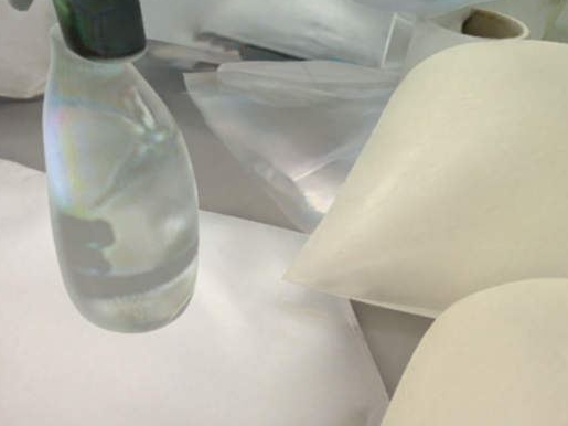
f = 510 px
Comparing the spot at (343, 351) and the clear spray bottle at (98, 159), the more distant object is the spot at (343, 351).
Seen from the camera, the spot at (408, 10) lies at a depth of 466 mm.
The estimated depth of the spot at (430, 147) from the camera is 283 mm.
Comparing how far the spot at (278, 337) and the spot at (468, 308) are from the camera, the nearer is the spot at (468, 308).
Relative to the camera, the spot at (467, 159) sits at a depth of 271 mm.
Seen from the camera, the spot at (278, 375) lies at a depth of 259 mm.
